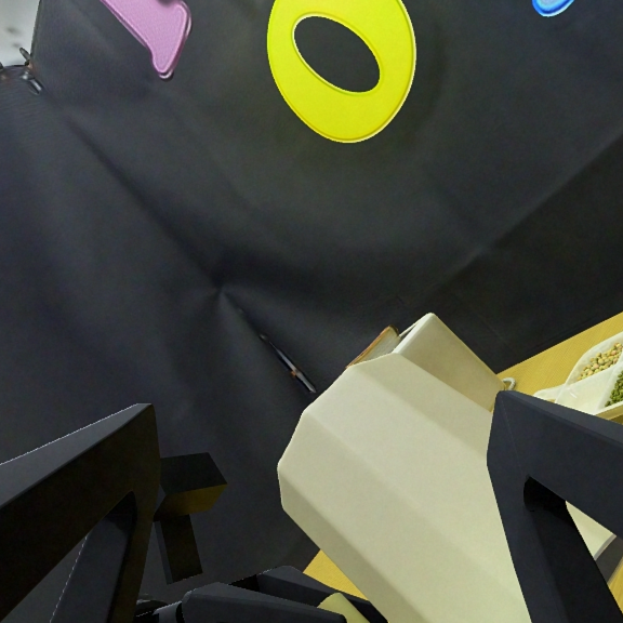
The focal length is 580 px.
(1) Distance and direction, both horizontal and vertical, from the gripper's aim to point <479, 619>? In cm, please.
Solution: 4.8 cm to the right and 9.0 cm down.
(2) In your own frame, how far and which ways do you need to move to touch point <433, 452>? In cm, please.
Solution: 4.1 cm to the right, 6.3 cm down and 7.8 cm forward.
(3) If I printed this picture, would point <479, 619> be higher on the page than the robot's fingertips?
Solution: No.
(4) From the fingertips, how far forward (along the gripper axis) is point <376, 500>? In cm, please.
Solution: 7.2 cm.
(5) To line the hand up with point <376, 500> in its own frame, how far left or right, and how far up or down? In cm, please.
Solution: 2.3 cm to the right and 7.8 cm down.
